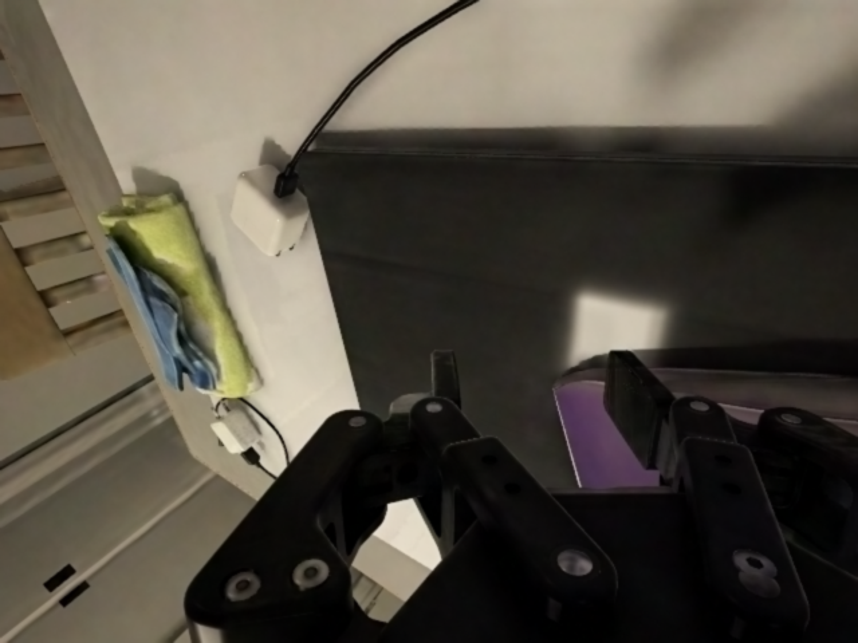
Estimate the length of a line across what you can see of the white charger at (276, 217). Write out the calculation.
Actual span ≈ 5.5 cm
Opposite edges: (237, 178), (298, 239)
Span in the image = √((298 - 237)² + (239 - 178)²) = 86 px
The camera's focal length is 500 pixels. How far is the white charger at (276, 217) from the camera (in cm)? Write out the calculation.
Depth = focal length × actual span / span in the image = 500 × 5.5 / 86 = 32.0 cm
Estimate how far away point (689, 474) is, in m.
0.093
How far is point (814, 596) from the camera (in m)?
0.074
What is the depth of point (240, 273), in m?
0.433
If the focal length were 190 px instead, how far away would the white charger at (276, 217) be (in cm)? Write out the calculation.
Depth = focal length × actual span / span in the image = 190 × 5.5 / 86 = 12.2 cm
